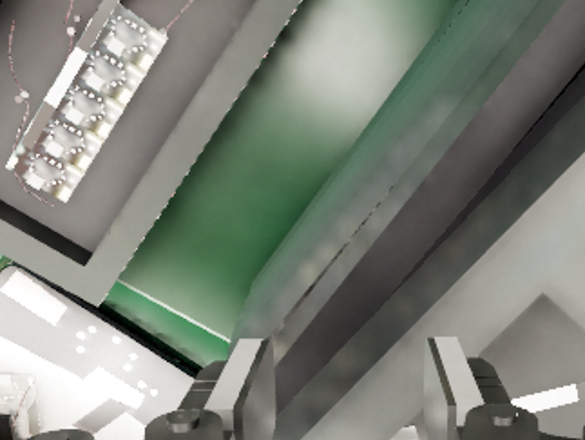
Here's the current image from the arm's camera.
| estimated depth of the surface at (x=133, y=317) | 19.1 inches. |
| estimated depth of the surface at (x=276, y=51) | 16.0 inches. |
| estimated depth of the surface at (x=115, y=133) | 16.4 inches. |
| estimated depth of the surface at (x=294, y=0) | 14.6 inches. |
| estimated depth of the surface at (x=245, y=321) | 14.0 inches. |
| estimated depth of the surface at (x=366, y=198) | 11.0 inches. |
